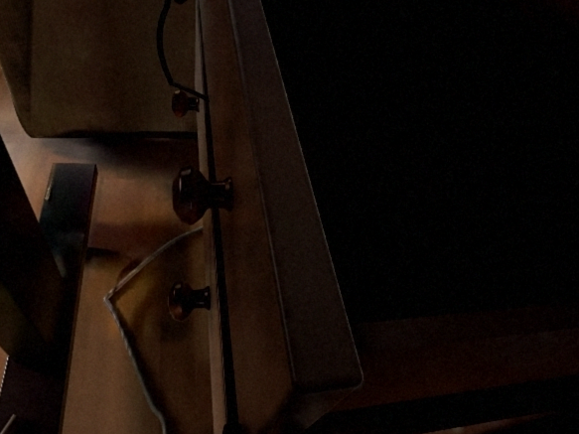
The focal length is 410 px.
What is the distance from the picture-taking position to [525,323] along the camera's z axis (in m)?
0.126

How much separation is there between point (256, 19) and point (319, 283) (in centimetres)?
12.2

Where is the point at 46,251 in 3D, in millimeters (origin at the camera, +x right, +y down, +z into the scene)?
(-295, 40, 489)

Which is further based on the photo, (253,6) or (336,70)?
(336,70)

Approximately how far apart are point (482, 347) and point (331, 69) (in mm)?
252

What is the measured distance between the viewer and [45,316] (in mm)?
491

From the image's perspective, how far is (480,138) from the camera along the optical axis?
306 millimetres

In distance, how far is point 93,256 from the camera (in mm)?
767

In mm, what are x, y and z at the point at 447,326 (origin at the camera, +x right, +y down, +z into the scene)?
(45, 30, 120)

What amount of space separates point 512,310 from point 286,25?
303mm

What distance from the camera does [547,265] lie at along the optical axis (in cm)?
24.5

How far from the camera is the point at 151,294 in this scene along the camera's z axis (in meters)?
0.748

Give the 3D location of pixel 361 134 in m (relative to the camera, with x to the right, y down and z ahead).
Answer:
(0.049, -0.058, 0.281)

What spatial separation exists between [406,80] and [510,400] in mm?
238

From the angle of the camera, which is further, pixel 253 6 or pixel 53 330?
pixel 53 330

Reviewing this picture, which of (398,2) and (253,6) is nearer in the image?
(253,6)

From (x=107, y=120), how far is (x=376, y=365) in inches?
33.86

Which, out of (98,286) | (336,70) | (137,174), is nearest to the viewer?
(336,70)

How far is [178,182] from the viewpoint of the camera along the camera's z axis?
16.1 cm

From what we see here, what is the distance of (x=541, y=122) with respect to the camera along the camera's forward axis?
0.336 meters

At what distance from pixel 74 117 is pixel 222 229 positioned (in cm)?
75.4

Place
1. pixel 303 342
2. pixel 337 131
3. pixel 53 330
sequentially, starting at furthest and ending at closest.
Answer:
pixel 53 330
pixel 337 131
pixel 303 342

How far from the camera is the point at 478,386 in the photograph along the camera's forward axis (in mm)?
189
